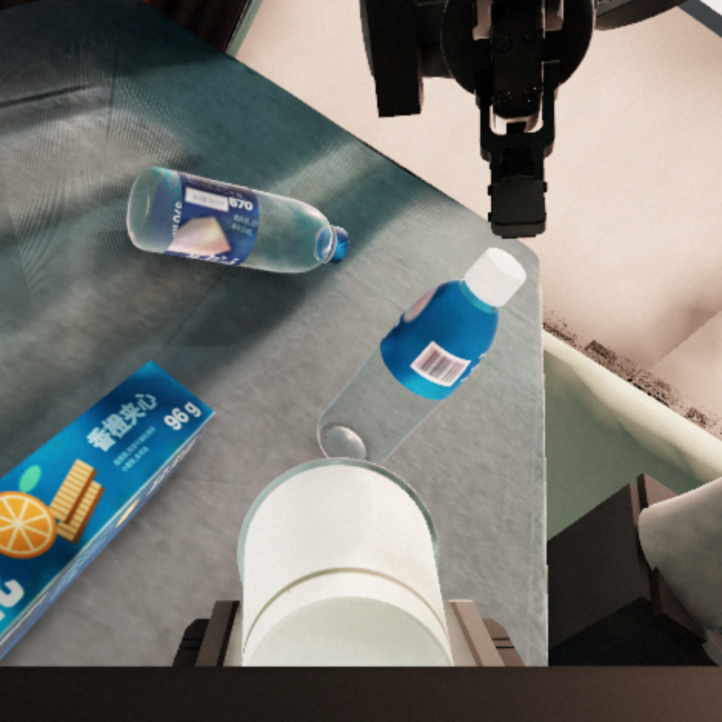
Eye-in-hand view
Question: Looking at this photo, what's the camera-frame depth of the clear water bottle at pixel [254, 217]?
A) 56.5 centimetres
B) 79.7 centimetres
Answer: A)

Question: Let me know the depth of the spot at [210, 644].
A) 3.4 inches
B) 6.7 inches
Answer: B)

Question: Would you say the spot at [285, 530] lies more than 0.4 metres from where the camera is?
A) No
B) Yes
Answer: A)

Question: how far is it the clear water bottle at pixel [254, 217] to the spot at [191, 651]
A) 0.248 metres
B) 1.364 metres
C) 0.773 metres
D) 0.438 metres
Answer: D)

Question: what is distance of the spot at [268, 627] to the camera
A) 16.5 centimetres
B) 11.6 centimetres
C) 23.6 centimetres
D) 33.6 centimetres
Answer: A)

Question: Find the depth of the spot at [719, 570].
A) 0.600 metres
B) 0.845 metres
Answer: A)

